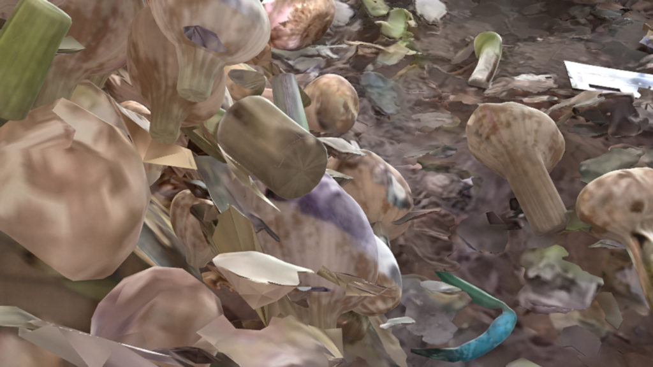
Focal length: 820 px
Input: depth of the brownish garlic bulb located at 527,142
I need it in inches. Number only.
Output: 17.8
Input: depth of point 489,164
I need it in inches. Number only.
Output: 18.5
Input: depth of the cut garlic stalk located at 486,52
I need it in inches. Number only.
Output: 23.0
